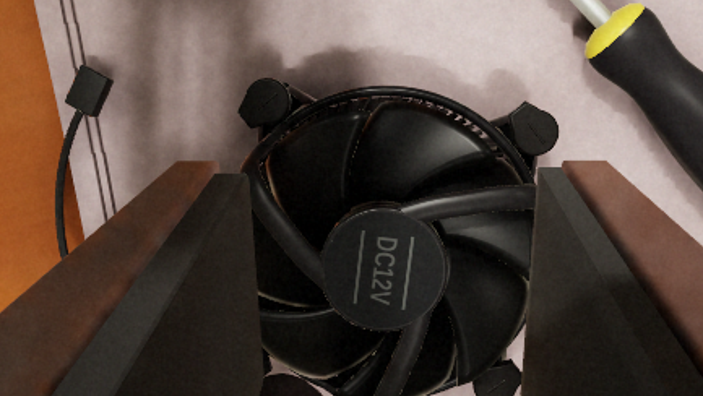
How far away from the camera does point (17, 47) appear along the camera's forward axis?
247 mm

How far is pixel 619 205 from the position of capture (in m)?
0.058

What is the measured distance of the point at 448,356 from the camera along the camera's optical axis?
213 mm

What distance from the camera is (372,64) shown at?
0.786 ft

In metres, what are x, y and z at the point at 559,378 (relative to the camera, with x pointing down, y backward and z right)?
(0.014, -0.058, 0.016)

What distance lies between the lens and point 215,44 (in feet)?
0.792

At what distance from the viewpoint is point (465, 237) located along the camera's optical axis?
0.200m

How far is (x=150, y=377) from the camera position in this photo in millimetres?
42

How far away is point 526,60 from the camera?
23.7 cm

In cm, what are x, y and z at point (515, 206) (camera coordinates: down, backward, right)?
(0.2, -18.9, 4.1)

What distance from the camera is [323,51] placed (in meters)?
0.240

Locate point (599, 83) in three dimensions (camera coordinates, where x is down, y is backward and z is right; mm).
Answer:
(-35, -236, 76)
